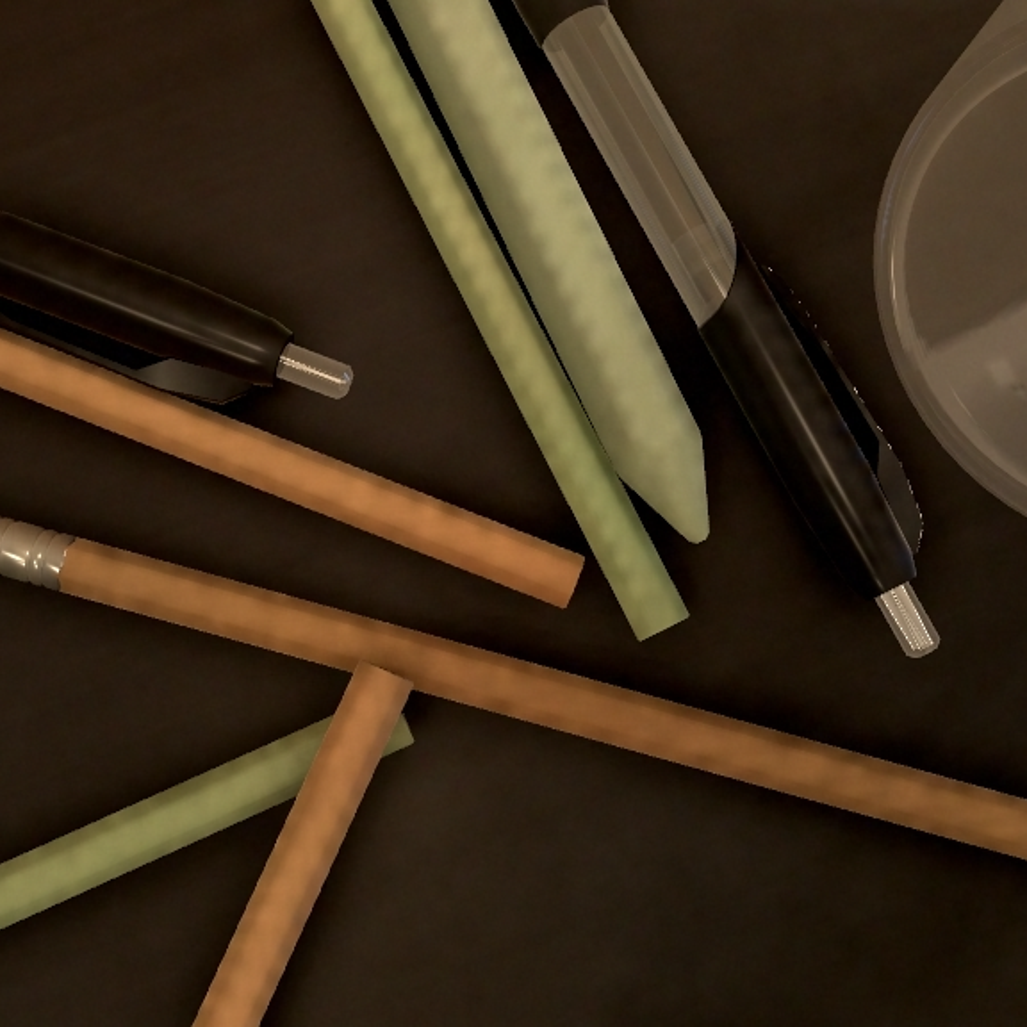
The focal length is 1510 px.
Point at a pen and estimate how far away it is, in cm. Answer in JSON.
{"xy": [833, 466], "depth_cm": 19.2}
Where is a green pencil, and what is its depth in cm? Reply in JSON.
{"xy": [427, 173], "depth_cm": 20.1}
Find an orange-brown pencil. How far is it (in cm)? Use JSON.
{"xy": [366, 706], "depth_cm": 18.5}
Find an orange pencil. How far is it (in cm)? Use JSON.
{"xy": [120, 409], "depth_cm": 19.7}
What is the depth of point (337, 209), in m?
0.208
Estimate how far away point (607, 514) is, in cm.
19.5
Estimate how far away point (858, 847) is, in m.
0.197
